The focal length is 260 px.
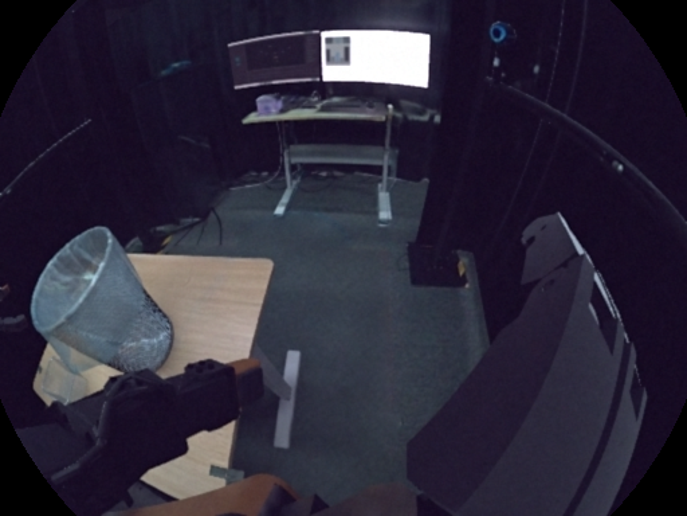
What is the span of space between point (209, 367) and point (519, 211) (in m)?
1.129

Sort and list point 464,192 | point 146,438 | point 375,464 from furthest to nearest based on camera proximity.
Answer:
point 464,192
point 375,464
point 146,438

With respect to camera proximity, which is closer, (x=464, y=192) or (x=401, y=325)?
(x=464, y=192)

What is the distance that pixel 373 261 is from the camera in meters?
1.446

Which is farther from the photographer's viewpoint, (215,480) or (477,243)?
(477,243)

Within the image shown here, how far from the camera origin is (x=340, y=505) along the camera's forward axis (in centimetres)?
2.7

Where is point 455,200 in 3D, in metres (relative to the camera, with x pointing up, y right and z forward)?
(0.271, 0.531, 1.114)

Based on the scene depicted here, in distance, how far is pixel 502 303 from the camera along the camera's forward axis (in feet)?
3.145

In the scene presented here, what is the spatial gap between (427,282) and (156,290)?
122.8 centimetres

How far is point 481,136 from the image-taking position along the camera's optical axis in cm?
84.6

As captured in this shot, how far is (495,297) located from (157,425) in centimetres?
124.3

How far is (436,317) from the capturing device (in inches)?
46.73

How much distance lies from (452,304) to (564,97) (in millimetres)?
1078

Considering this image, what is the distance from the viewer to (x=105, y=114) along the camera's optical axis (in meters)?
0.932

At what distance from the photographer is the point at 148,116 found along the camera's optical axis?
1065 millimetres

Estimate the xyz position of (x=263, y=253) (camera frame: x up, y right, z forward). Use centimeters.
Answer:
(2.9, -48.6, 150.4)

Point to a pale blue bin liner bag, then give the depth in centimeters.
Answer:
(83, 280), 35.7 centimeters

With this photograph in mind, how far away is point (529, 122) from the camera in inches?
29.04
